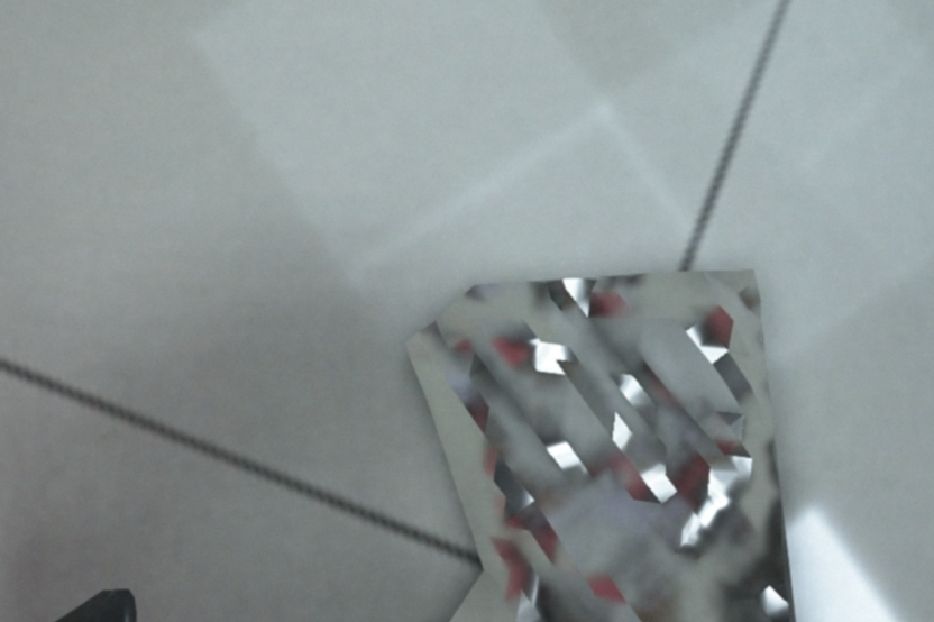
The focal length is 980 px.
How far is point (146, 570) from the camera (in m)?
0.184
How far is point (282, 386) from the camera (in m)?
0.191
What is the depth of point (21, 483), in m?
0.187
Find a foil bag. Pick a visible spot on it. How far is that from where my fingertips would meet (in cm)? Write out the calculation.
Where the fingertips would meet: at (571, 549), depth: about 12.3 cm
Foil bag: at (575, 410), depth: about 17.5 cm
Forward = object depth - fingertip depth = 17.5 - 12.3 = 5.2 cm
Right of the fingertips: about 0.0 cm
Down from the fingertips: about -0.9 cm
Total distance = sqrt(forward^2 + right^2 + down^2) = sqrt(5.2^2 + 0.0^2 + (-0.9)^2) = 5.3 cm
